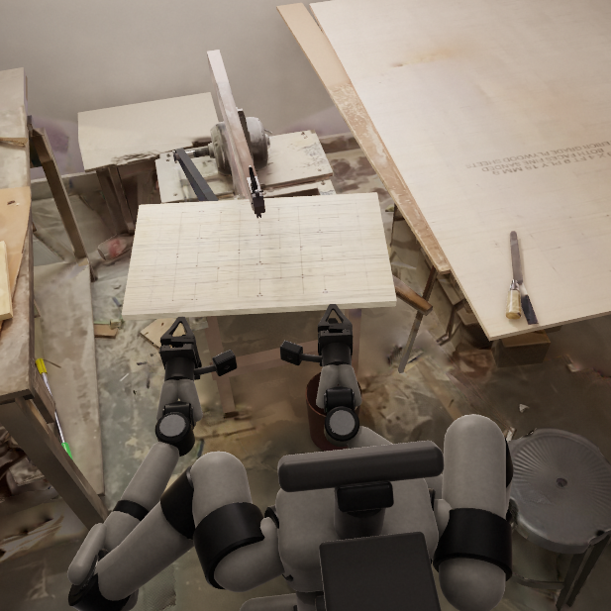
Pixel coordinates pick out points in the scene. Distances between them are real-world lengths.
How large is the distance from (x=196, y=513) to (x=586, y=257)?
45.82 inches

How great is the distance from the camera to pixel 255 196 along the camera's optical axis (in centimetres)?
138.4

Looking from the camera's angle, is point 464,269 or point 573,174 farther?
point 573,174

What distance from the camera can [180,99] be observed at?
2666 mm

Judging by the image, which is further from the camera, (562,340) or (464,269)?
(562,340)

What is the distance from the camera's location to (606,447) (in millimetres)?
2081

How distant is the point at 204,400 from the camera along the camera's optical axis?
2225 mm

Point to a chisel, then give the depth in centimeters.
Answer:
(521,300), 150.3 centimeters

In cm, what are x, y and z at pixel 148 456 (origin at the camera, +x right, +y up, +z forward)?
(-27.4, -26.1, 114.5)

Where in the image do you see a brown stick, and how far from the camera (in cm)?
[403, 295], 162.4 cm

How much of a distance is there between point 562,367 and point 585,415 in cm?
19.0

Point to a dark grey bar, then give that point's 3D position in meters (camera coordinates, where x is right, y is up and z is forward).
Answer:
(204, 192), at (-0.274, 0.307, 1.785)

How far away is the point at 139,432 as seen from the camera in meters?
2.152

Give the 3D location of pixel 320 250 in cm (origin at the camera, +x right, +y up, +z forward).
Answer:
(3.3, 12.4, 146.8)

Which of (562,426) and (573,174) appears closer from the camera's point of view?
(573,174)

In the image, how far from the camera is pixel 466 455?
0.869 meters

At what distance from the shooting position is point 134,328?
243.4 cm

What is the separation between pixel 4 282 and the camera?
61.41 inches

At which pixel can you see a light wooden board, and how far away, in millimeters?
[355, 261], 1441 millimeters

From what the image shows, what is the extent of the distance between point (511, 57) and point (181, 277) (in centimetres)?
143.9

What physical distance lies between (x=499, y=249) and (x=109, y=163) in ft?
4.861
